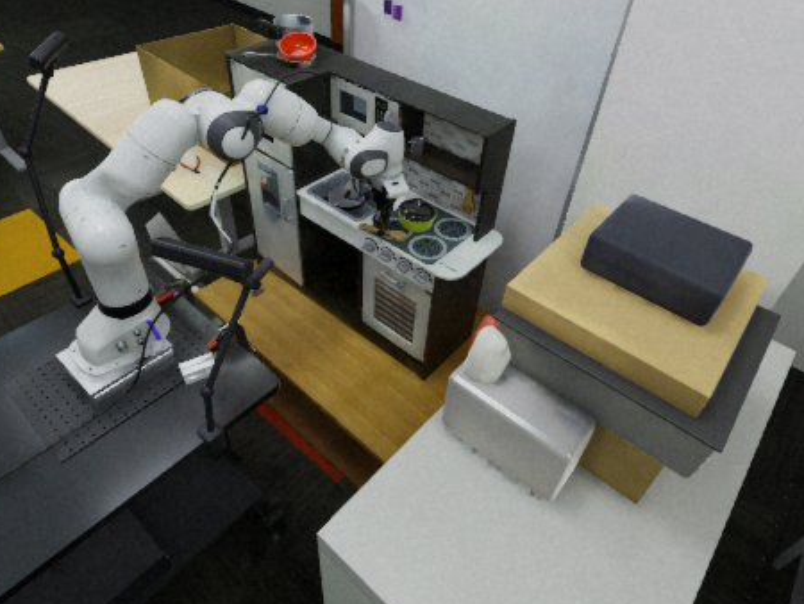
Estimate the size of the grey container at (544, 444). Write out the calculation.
Physical size ≈ 22.1 cm
Edge pixels: (448, 378), (576, 464)
Apparent size = √((576 − 448)² + (464 − 378)²) = 154 px
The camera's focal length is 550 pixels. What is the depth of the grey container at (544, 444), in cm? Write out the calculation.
Depth = focal length × physical size / apparent size = 550 × 22.1 / 154 = 78.9 cm
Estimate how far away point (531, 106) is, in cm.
170.2
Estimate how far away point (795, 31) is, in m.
0.964
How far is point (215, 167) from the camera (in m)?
2.197
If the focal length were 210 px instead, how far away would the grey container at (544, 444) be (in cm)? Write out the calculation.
Depth = focal length × physical size / apparent size = 210 × 22.1 / 154 = 30.1 cm
